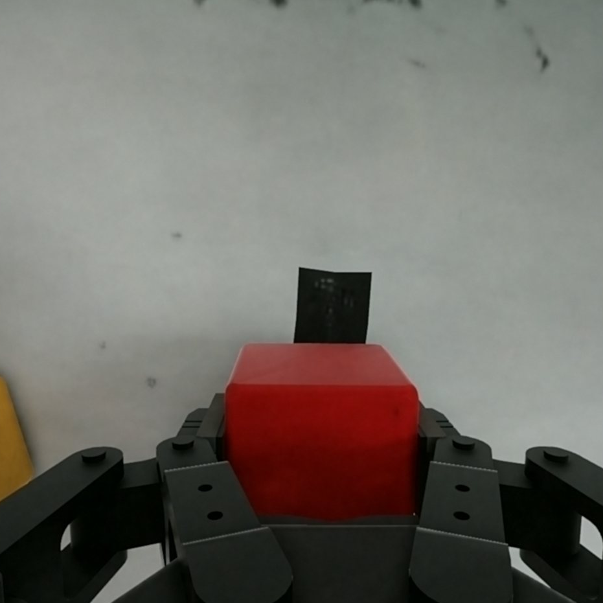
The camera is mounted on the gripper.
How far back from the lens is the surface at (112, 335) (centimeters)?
20.9 cm.
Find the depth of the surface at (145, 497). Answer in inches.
4.3 in.
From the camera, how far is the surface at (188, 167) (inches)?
7.8 in.
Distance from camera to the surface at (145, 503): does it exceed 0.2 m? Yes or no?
No.
